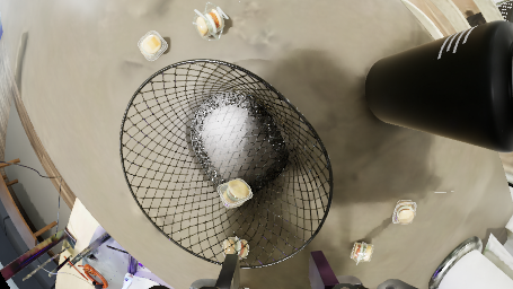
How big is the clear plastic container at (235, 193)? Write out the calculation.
Real span ≈ 3.2 cm
Opposite edges: (230, 180), (240, 205)
Apparent span = √((240 - 230)² + (205 - 180)²) = 27 px
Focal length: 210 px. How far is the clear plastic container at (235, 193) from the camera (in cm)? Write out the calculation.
Depth = focal length · real span / apparent span = 210 · 3.2 / 27 = 24.9 cm
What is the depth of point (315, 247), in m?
0.28
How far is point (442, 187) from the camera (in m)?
0.27
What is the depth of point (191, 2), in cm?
25.6
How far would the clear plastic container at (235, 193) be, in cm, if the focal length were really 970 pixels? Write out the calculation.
Depth = focal length · real span / apparent span = 970 · 3.2 / 27 = 115.0 cm
